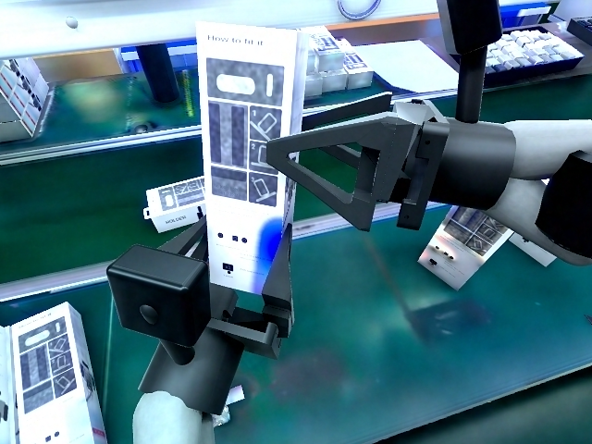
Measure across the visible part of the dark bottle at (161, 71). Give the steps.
Real span ≈ 6.2 cm
Opposite edges: (145, 76), (172, 68)
Span in the image = √((172 - 145)² + (76 - 68)²) = 28 px
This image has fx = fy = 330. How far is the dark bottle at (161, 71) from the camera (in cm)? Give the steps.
Distance from the camera = focal length × real span / span in the image = 330 × 6.2 / 28 = 73.1 cm
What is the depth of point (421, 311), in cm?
46.5
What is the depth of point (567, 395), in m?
1.035
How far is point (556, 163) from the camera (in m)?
0.186
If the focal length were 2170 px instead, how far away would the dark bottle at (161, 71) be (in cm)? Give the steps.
Distance from the camera = focal length × real span / span in the image = 2170 × 6.2 / 28 = 480.5 cm
